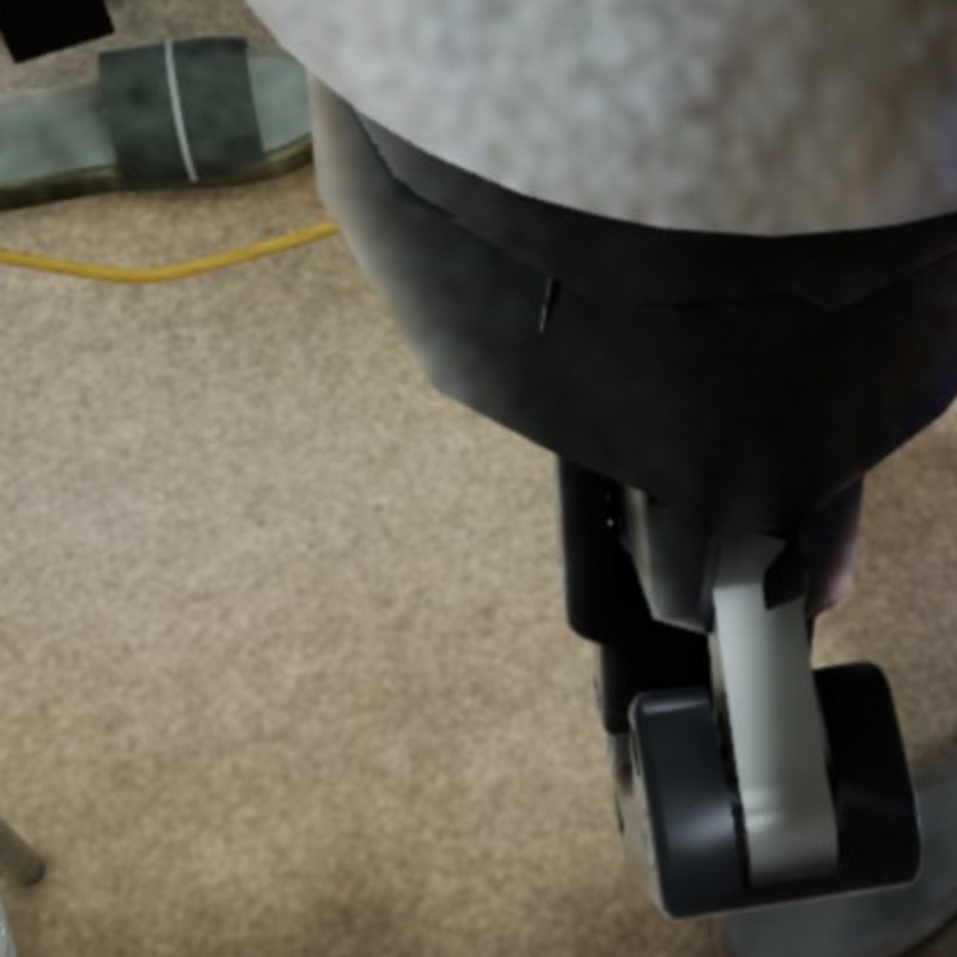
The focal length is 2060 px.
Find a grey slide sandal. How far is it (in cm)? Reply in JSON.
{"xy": [162, 139], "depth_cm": 140.7}
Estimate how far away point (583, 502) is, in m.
0.229
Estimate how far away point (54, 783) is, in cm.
126.3
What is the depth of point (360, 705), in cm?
129.3
